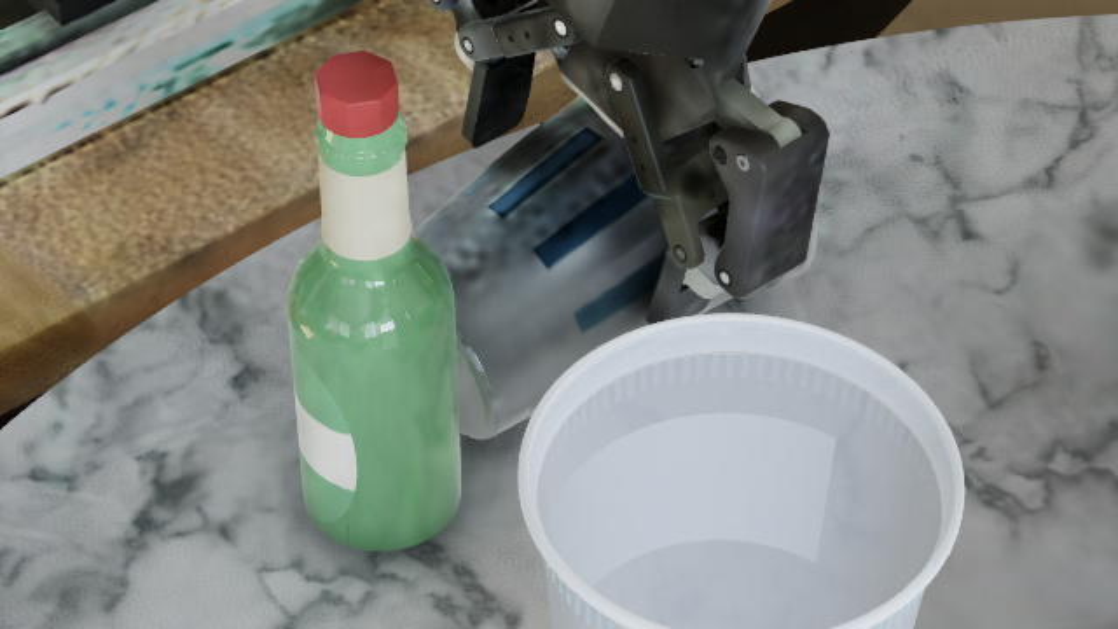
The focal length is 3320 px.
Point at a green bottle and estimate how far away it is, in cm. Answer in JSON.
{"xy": [350, 374], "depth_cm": 96.2}
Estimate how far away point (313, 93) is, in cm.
120.5
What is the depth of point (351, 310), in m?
0.951
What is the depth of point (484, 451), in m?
1.051
